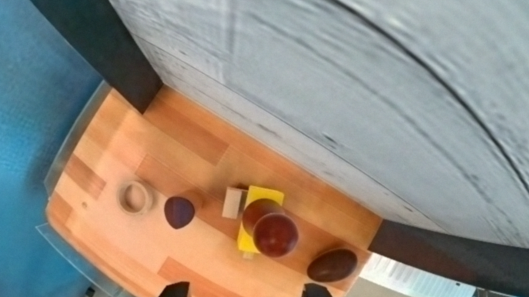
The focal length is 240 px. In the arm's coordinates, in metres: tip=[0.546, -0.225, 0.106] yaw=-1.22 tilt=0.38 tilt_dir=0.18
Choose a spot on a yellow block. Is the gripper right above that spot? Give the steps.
Yellow block: at (258, 195)
Where the gripper would land: (235, 226)
Offset right in the picture ≈ 0.018 m
Offset up in the picture ≈ 0.043 m
Picture right, in the arm's axes = (cos(yaw), sin(yaw)) = (cos(-1.22), sin(-1.22)) = (0.344, -0.939)
Picture up, in the arm's axes = (-sin(yaw), cos(yaw)) = (0.939, 0.344)
Move = offset right × picture right + offset up × picture up = 0.018 × (0.344, -0.939) + 0.043 × (0.939, 0.344) = (0.047, -0.002) m
Goal = tip + move = (0.546, -0.225) + (0.047, -0.002) = (0.593, -0.227) m
Length of the move = √(0.047² + (-0.002)²) = 0.047 m
Lined up (within 0.02 m)? 0.047 ≥ 0.02, so no
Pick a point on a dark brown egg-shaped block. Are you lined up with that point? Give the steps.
Dark brown egg-shaped block: at (329, 272)
Where the gripper would land: (235, 226)
Offset right in the picture ≈ 0.098 m
Offset up in the picture ≈ -0.050 m
Picture right, in the arm's axes = (cos(yaw), sin(yaw)) = (cos(-1.22), sin(-1.22)) = (0.344, -0.939)
Picture up, in the arm's axes = (-sin(yaw), cos(yaw)) = (0.939, 0.344)
Move = offset right × picture right + offset up × picture up = 0.098 × (0.344, -0.939) + (-0.050) × (0.939, 0.344) = (-0.013, -0.109) m
Goal = tip + move = (0.546, -0.225) + (-0.013, -0.109) = (0.533, -0.334) m
Length of the move = √((-0.013)² + (-0.109)²) = 0.110 m
Lined up (within 0.02 m)? 0.110 ≥ 0.02, so no
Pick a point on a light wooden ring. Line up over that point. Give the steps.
Light wooden ring: at (146, 207)
Where the gripper would land: (235, 226)
Offset right in the picture ≈ -0.096 m
Offset up in the picture ≈ 0.021 m
Picture right, in the arm's axes = (cos(yaw), sin(yaw)) = (cos(-1.22), sin(-1.22)) = (0.344, -0.939)
Picture up, in the arm's axes = (-sin(yaw), cos(yaw)) = (0.939, 0.344)
Move = offset right × picture right + offset up × picture up = -0.096 × (0.344, -0.939) + 0.021 × (0.939, 0.344) = (-0.013, 0.097) m
Goal = tip + move = (0.546, -0.225) + (-0.013, 0.097) = (0.533, -0.128) m
Length of the move = √((-0.013)² + 0.097²) = 0.098 m
Already lined up (within 0.02 m)? 0.098 ≥ 0.02, so no
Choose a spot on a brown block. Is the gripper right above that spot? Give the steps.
Brown block: at (189, 206)
Where the gripper would land: (235, 226)
Offset right in the picture ≈ -0.041 m
Offset up in the picture ≈ 0.033 m
Picture right, in the arm's axes = (cos(yaw), sin(yaw)) = (cos(-1.22), sin(-1.22)) = (0.344, -0.939)
Picture up, in the arm's axes = (-sin(yaw), cos(yaw)) = (0.939, 0.344)
Move = offset right × picture right + offset up × picture up = -0.041 × (0.344, -0.939) + 0.033 × (0.939, 0.344) = (0.017, 0.050) m
Goal = tip + move = (0.546, -0.225) + (0.017, 0.050) = (0.563, -0.175) m
Length of the move = √(0.017² + 0.050²) = 0.053 m
Lined up (within 0.02 m)? 0.053 ≥ 0.02, so no
